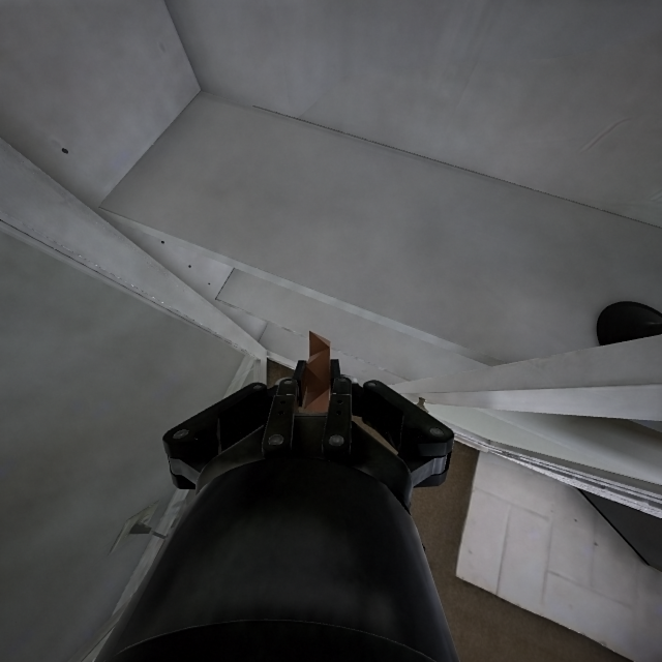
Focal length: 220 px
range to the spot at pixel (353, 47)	249 millimeters
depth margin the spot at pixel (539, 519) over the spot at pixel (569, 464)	343 millimeters
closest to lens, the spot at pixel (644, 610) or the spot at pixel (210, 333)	the spot at pixel (210, 333)
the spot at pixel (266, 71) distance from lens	300 millimeters
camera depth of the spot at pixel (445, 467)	106 millimeters
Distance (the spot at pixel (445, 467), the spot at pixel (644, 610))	1559 millimeters
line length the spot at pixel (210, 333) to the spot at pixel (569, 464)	877 millimeters
